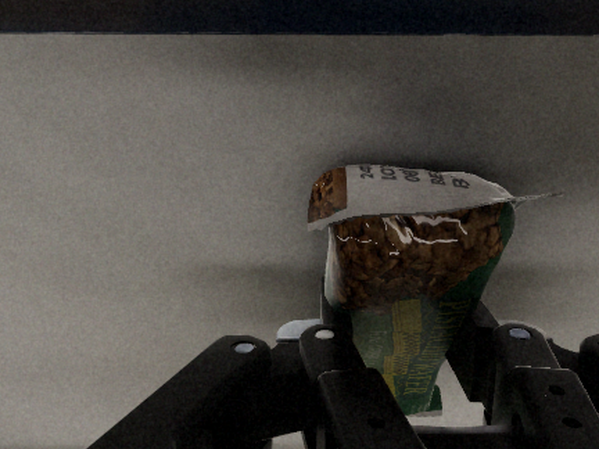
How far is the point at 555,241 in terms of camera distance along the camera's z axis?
0.155 metres

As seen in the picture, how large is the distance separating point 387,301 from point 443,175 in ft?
0.112

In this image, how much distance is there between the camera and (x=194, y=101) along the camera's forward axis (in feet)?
0.379

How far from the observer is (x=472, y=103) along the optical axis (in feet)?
0.380

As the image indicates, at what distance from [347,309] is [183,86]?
0.067 metres

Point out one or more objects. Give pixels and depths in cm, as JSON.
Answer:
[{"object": "green packet", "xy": [390, 239], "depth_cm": 12.1}]

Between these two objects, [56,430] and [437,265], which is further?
[56,430]

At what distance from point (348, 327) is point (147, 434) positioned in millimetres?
57

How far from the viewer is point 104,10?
0.108m

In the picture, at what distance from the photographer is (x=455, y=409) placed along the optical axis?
0.851 feet

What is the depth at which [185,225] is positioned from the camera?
148 mm

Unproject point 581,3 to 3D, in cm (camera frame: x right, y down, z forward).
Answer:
(5.9, -4.6, 11.0)

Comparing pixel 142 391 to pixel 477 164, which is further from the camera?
pixel 142 391

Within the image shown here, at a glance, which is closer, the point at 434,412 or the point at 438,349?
the point at 438,349

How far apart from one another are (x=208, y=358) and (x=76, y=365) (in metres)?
0.127

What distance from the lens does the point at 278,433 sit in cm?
11.9

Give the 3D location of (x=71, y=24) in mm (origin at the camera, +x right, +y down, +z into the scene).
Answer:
(-44, -39, 104)

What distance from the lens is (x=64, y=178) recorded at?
0.437 ft
